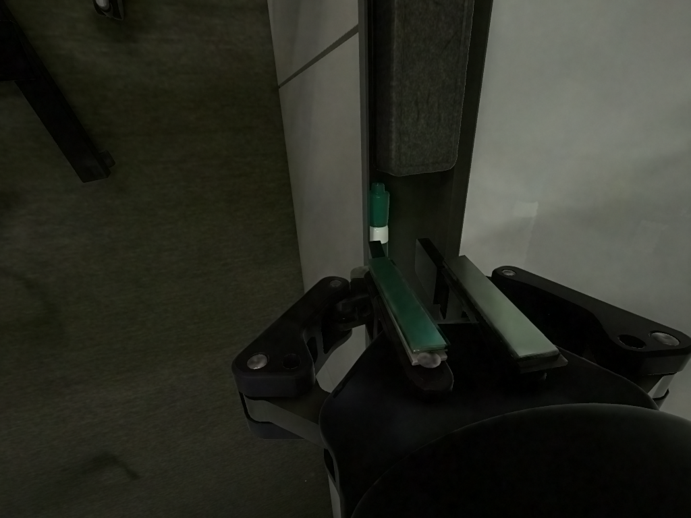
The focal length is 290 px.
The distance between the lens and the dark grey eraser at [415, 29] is 6 in.
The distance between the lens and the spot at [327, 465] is 3 in.
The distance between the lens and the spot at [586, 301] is 4 in.
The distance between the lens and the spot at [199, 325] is 46 in.
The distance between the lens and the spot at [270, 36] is 35 in.
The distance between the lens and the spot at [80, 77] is 31 in.
